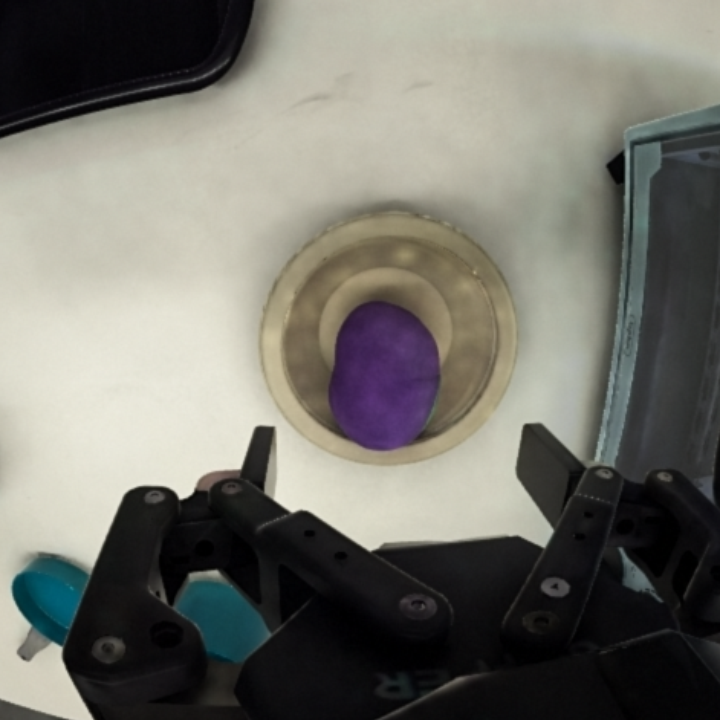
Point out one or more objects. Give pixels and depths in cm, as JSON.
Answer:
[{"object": "black baking tray", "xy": [43, 29], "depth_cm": 24.3}, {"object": "purple eggplant", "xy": [392, 384], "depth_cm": 25.9}]

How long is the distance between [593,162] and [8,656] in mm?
811

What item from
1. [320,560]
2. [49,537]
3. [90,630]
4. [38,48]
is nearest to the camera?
[90,630]

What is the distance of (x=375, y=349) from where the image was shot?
0.26 m

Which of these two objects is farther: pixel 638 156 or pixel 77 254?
pixel 77 254

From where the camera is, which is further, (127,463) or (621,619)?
(127,463)

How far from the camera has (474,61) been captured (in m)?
0.27

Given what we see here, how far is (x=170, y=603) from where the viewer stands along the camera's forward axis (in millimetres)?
99

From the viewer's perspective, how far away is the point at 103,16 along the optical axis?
0.24 m

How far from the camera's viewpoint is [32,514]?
1.169 ft

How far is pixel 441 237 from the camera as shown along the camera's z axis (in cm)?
26.8

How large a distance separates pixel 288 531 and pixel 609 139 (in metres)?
0.34

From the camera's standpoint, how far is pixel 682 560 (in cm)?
9.8

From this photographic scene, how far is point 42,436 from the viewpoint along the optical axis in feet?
1.10

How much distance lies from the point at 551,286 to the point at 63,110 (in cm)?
35.0

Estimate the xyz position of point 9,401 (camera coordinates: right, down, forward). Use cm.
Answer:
(-28.6, 4.0, 32.5)

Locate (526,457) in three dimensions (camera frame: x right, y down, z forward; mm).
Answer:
(58, 34, 160)

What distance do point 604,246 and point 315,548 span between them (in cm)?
31.3
